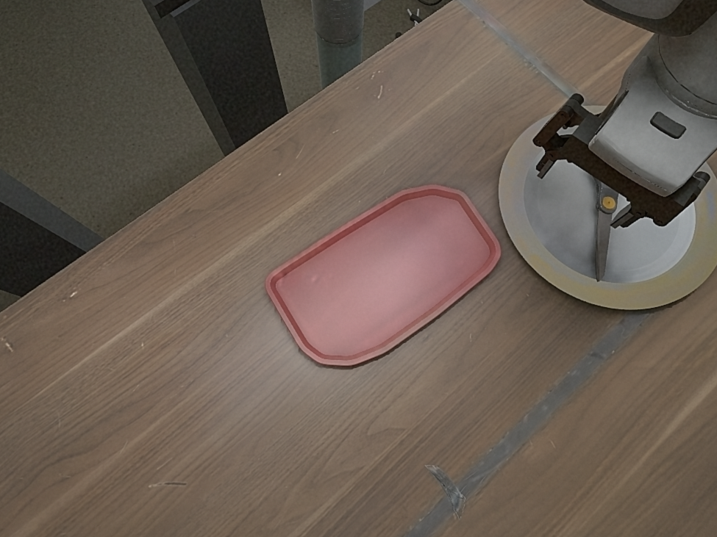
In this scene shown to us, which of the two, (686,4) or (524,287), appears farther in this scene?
(524,287)

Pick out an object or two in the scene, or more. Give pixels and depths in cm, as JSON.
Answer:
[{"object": "pink tray", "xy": [345, 293], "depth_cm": 51.4}, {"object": "scissors", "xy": [605, 194], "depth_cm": 53.4}]

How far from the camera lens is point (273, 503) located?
0.45m

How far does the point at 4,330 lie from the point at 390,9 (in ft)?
5.67

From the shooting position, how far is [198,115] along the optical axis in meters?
1.62

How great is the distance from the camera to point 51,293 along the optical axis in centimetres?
51.9

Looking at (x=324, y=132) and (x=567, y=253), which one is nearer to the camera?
(x=567, y=253)

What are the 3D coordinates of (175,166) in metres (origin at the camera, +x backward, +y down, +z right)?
(-1.557, -0.351, -0.629)

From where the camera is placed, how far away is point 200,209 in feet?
1.80

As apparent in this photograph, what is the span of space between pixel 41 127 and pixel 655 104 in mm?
1899

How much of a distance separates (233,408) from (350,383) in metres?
0.13

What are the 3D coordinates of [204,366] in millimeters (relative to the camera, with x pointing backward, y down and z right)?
(-493, 107, -168)

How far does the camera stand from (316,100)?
1.958 feet

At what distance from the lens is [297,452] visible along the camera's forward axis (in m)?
0.47

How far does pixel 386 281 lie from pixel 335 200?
0.394ft

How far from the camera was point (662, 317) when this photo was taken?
0.51m

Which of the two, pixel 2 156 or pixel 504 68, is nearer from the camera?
pixel 504 68

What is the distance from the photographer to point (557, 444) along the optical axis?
0.47 m
